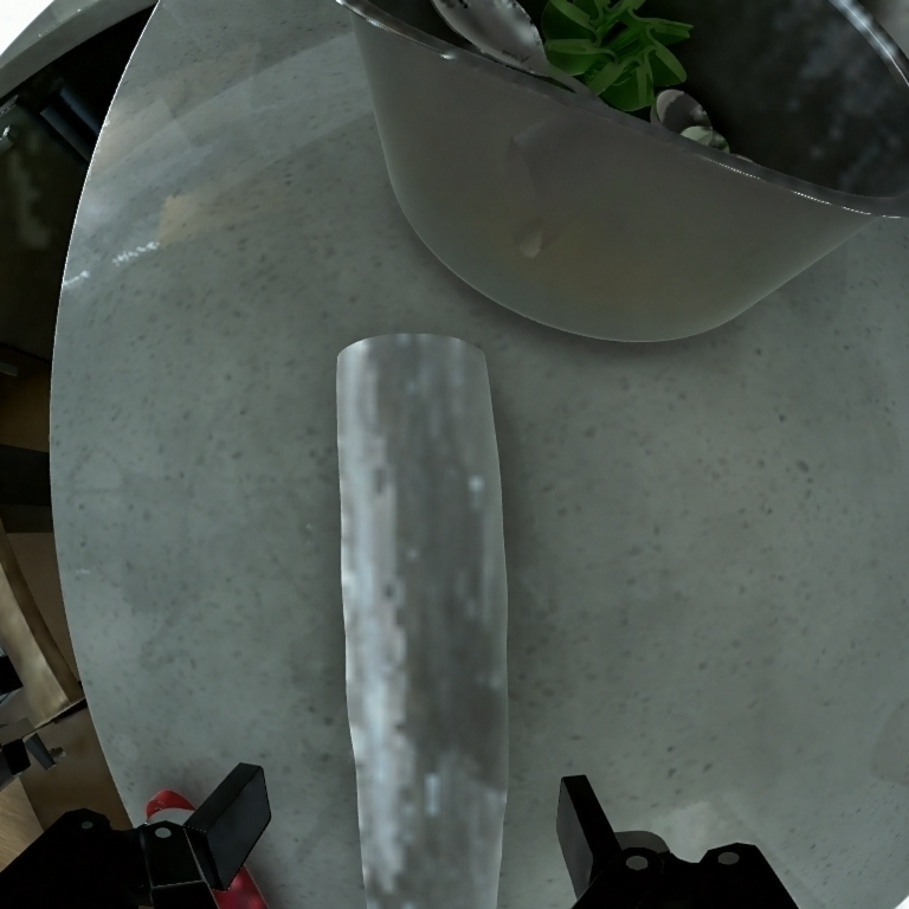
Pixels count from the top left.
The displacement from the fingertips to pixel 676,129 in the end-effector frame is 110 mm right, 244 mm up and 10 mm forward.
The TCP reaches pixel 191,808 after a tool-frame translation of 87 mm left, 34 mm down and 8 mm forward.
The lateral shift required before the jaws line up with pixel 645,114 is 97 mm right.
